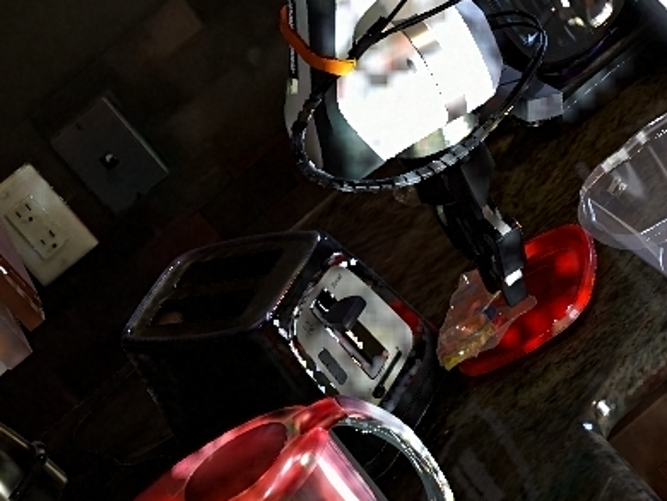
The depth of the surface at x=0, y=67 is 257cm.
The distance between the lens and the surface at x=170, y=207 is 267cm.
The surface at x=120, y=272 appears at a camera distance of 268cm.
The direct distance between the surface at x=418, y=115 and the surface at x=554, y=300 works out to 32cm.
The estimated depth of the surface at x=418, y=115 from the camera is 201cm.
